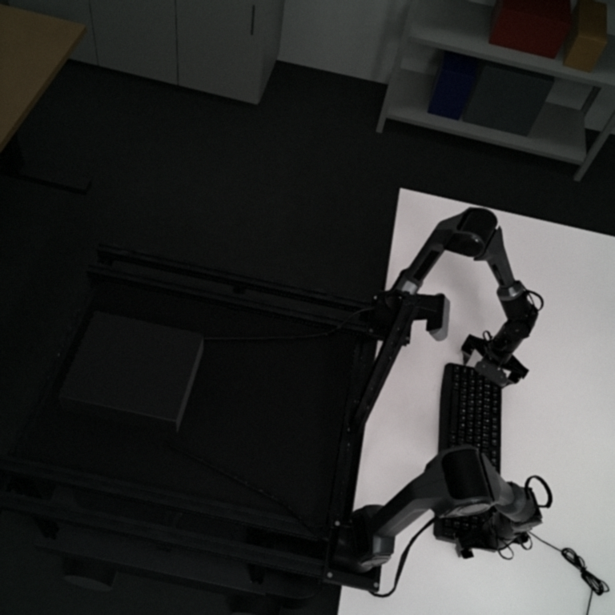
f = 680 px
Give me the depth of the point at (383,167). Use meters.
3.20 m
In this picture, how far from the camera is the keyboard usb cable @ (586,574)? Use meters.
1.44 m
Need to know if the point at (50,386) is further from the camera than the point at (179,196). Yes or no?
no
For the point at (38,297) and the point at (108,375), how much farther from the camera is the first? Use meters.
1.05 m
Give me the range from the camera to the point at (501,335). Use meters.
1.55 m
